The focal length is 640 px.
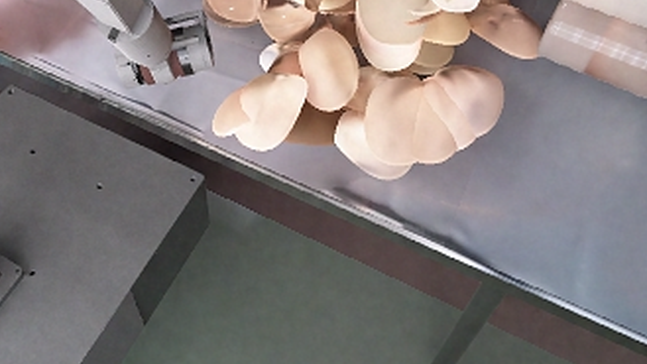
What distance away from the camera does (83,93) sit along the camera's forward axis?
3.295ft

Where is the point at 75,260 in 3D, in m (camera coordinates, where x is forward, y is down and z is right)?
(1.199, 0.157, -0.475)

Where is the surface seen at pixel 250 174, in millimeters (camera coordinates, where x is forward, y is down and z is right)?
(969, -11, -109)

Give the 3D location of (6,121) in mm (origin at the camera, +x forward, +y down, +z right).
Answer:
(1354, -130, -720)

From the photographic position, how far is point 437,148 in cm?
89.1

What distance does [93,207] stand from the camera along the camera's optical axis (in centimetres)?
126.2

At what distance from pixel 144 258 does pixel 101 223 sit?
4.78 inches

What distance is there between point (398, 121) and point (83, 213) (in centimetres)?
69.7

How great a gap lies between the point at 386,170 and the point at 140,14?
426 millimetres

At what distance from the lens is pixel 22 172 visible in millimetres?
1289

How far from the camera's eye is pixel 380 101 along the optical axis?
91.9 cm

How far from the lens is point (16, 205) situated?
49.07 inches

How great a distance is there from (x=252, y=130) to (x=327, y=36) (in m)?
0.184

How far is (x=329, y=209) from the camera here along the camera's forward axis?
3.112 ft

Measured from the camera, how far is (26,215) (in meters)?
1.237

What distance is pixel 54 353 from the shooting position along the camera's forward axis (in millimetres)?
1107
